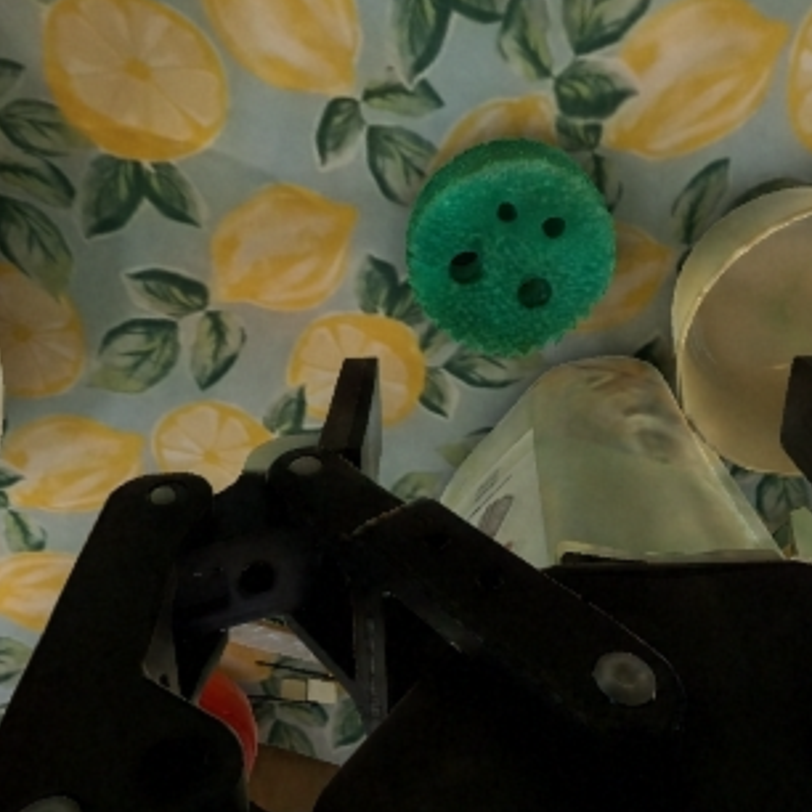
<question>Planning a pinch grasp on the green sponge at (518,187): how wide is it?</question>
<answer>9.6 centimeters.</answer>
